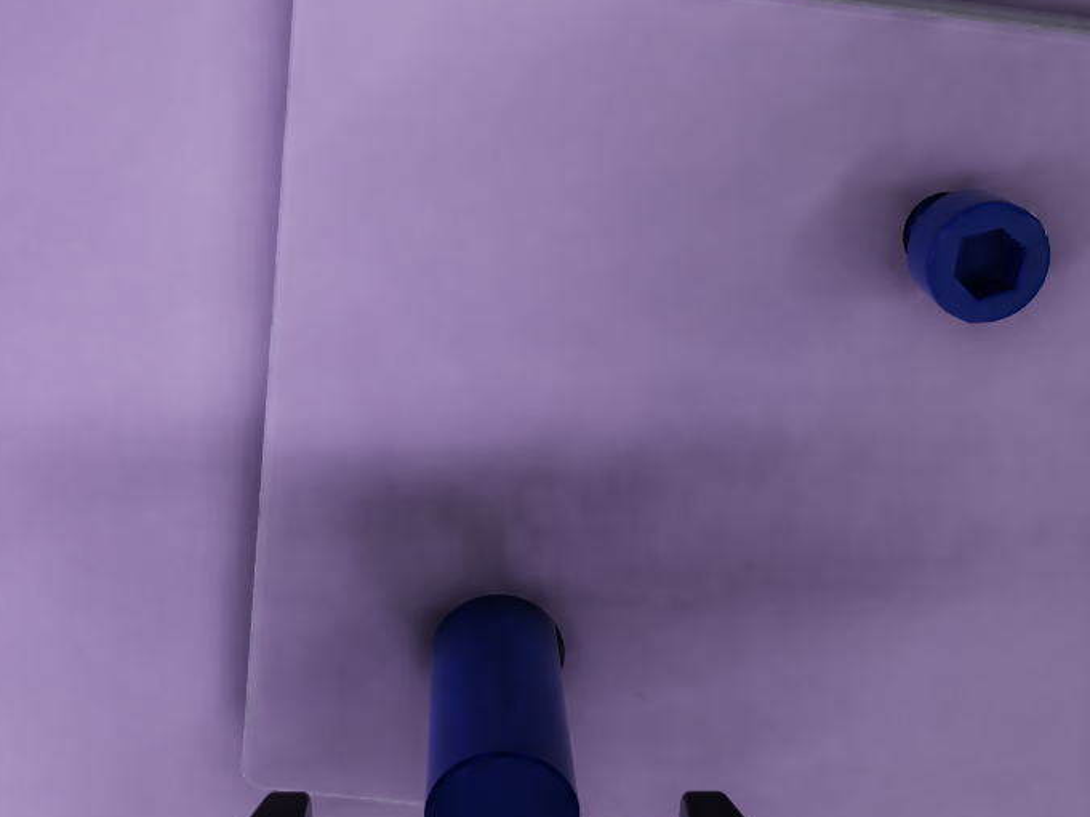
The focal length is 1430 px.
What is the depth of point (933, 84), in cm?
15.5
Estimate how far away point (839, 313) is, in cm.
16.5
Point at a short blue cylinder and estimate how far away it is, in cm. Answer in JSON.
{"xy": [488, 672], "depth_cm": 16.1}
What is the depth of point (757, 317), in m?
0.165
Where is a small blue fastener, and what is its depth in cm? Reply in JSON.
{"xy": [1001, 237], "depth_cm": 15.1}
